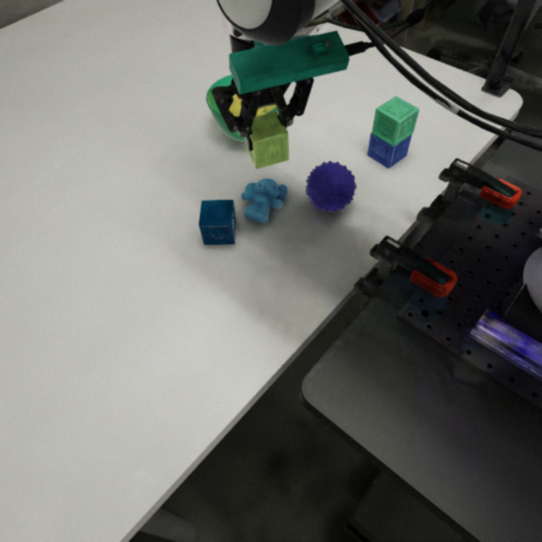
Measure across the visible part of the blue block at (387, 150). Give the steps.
True size ≈ 7.5 cm
Endpoints: (367, 150), (407, 151)
Apparent size = sqrt((407 - 367)^2 + (151 - 150)^2) = 40 px
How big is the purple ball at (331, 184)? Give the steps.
True size ≈ 8.4 cm
Endpoints: (331, 160), (331, 211)
Apparent size = 211 - 160 = 51 px
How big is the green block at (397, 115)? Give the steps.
True size ≈ 7.4 cm
Endpoints: (384, 140), (405, 101)
Apparent size = sqrt((405 - 384)^2 + (140 - 101)^2) = 44 px
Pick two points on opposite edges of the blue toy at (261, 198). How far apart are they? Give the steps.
True size ≈ 8.6 cm
Endpoints: (252, 220), (271, 178)
Apparent size = sqrt((271 - 252)^2 + (220 - 178)^2) = 46 px
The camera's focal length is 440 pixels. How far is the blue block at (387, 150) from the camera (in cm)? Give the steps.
Distance = focal length * true size / apparent size = 440 * 7.5 / 40 = 82.5 cm
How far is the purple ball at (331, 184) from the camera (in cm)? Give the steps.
Distance = focal length * true size / apparent size = 440 * 8.4 / 51 = 72.5 cm
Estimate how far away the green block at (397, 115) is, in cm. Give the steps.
Distance = focal length * true size / apparent size = 440 * 7.4 / 44 = 74.0 cm
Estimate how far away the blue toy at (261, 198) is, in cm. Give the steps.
Distance = focal length * true size / apparent size = 440 * 8.6 / 46 = 82.3 cm
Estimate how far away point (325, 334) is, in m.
1.47
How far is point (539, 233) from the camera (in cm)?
58.9
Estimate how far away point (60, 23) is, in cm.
121.6
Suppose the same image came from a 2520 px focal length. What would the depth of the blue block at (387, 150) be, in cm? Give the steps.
Distance = focal length * true size / apparent size = 2520 * 7.5 / 40 = 472.5 cm
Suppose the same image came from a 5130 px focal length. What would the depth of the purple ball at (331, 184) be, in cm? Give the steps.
Distance = focal length * true size / apparent size = 5130 * 8.4 / 51 = 844.9 cm
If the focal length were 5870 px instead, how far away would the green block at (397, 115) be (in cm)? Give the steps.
Distance = focal length * true size / apparent size = 5870 * 7.4 / 44 = 987.2 cm
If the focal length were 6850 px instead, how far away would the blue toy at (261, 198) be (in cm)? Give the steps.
Distance = focal length * true size / apparent size = 6850 * 8.6 / 46 = 1280.7 cm
